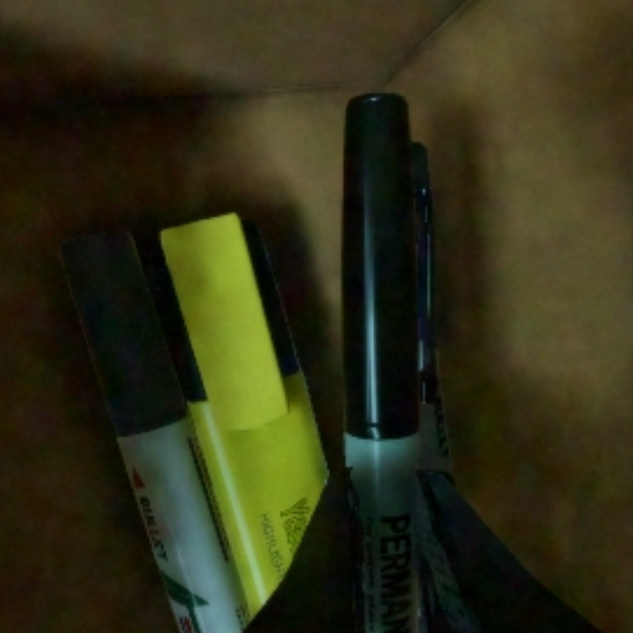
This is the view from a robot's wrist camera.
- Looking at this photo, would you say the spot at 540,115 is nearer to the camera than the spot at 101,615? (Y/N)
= Y
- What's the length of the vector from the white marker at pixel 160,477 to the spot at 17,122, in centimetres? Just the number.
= 7.4
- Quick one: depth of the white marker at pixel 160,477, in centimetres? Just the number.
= 12.3
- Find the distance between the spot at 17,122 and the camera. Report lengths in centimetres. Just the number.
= 13.4
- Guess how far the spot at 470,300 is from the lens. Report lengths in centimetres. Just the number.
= 12.8
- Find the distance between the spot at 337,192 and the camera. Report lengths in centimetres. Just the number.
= 15.0
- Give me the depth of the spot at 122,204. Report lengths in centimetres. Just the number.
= 13.8
